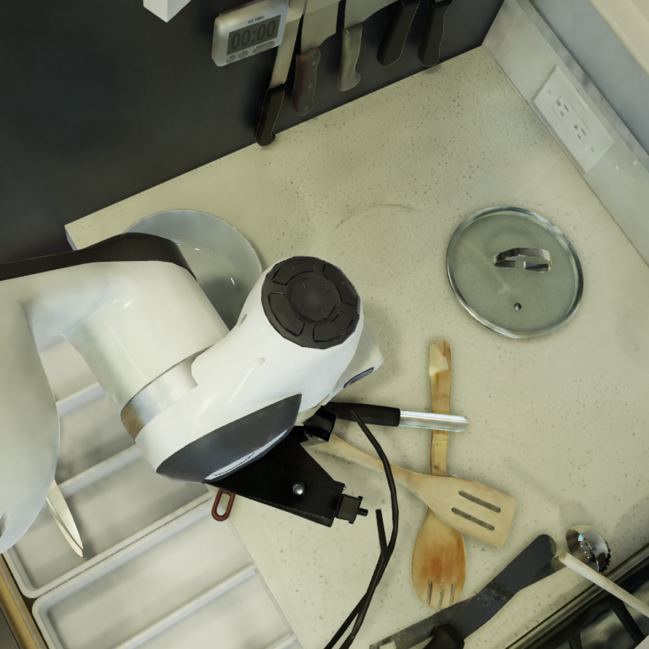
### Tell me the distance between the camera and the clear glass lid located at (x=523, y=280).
1.08 meters or so.

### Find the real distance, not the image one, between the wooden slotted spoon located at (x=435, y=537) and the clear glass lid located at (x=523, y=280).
Roughly 0.33 meters.

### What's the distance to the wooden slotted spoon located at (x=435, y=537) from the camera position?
Close to 0.96 meters.

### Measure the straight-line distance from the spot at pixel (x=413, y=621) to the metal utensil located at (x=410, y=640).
Roughly 0.02 meters.

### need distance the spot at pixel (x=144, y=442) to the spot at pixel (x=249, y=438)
Just about 0.07 meters.

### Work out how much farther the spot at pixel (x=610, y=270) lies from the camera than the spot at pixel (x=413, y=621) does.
Approximately 0.20 meters.

